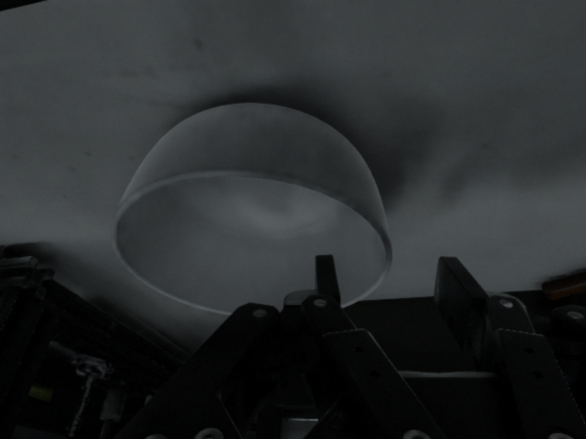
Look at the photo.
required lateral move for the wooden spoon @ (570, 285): Right
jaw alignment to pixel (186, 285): Left 10 centimetres / down 2 centimetres
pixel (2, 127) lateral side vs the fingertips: Left
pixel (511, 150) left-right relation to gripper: Right
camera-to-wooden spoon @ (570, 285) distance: 27 centimetres
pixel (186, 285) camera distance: 21 centimetres
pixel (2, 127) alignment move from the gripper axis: Left 17 centimetres / up 6 centimetres
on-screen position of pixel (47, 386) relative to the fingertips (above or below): Below
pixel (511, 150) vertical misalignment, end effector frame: Up 5 centimetres
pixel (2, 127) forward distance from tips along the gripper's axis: 3 centimetres
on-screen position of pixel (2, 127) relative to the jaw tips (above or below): Above
